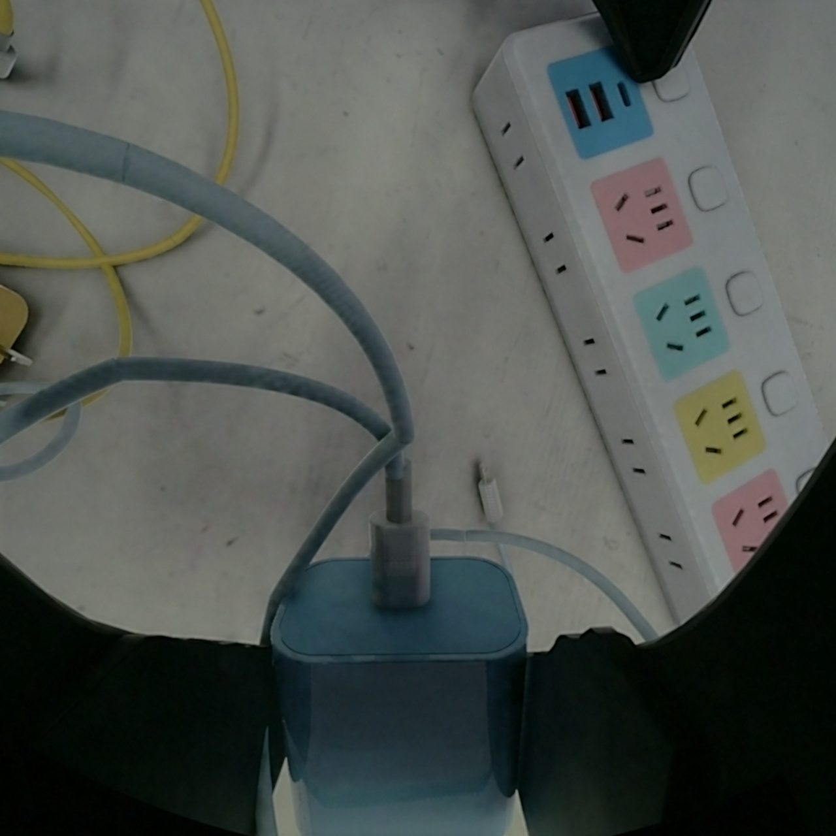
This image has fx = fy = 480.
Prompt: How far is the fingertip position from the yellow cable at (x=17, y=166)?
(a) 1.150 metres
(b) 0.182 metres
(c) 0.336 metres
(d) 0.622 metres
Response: b

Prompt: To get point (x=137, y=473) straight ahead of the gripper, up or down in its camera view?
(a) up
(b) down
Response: a

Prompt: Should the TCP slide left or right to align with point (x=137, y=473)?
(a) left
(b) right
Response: a

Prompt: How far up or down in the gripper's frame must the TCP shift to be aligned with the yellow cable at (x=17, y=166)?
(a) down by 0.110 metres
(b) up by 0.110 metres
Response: b

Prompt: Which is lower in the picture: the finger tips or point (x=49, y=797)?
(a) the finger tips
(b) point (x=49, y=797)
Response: b

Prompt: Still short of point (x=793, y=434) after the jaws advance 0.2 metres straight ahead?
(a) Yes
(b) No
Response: b

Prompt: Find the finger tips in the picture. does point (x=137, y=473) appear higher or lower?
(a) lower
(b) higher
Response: b

